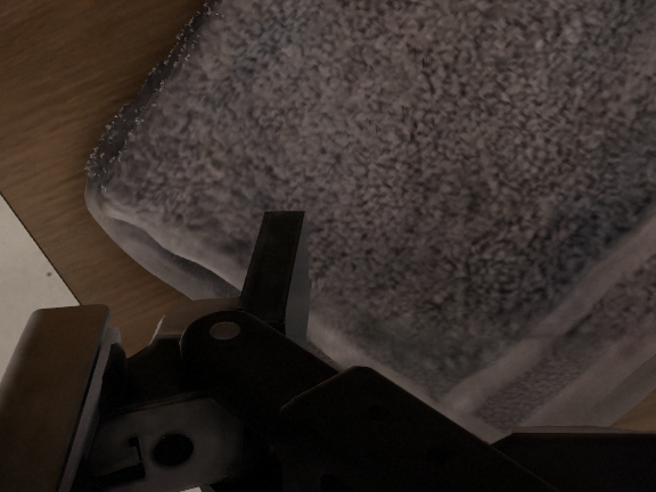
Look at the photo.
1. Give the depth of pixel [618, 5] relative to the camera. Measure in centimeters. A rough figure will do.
21 cm
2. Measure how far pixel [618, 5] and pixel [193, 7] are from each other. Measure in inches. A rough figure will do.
5 in
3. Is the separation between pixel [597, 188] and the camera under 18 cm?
No
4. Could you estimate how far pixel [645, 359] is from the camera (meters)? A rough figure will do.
0.25 m
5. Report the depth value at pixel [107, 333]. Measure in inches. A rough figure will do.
4 in
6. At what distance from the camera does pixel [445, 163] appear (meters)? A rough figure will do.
0.23 m
